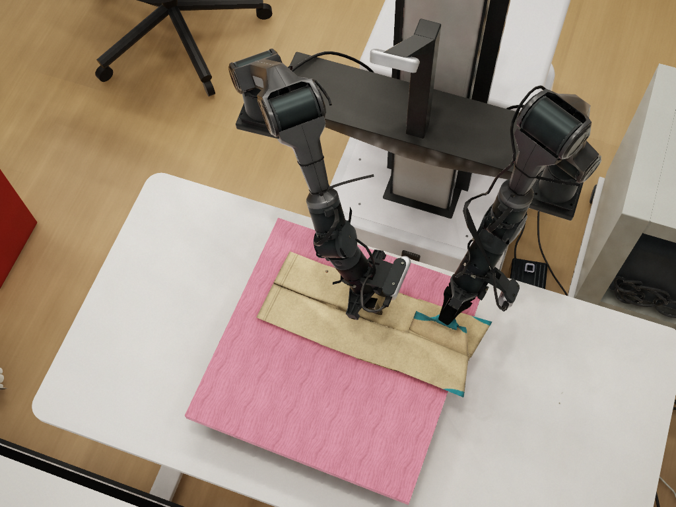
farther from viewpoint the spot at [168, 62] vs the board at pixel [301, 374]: the spot at [168, 62]
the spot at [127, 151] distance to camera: 2.9 m
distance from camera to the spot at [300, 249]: 1.8 m
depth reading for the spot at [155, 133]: 2.9 m
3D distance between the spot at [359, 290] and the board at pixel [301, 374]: 0.2 m
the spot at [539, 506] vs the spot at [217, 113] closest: the spot at [539, 506]
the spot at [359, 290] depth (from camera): 1.7 m
